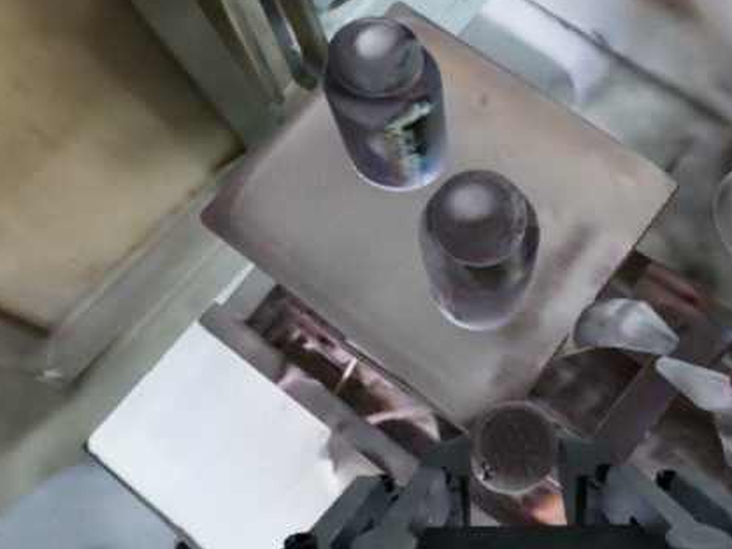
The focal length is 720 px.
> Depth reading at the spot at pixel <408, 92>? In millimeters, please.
305 millimeters
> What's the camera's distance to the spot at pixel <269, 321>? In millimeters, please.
539 millimeters
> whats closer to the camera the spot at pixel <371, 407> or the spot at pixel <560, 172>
The spot at pixel <560, 172>
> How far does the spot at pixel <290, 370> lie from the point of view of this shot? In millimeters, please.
487 millimeters
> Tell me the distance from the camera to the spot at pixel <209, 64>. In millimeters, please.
1292 millimeters
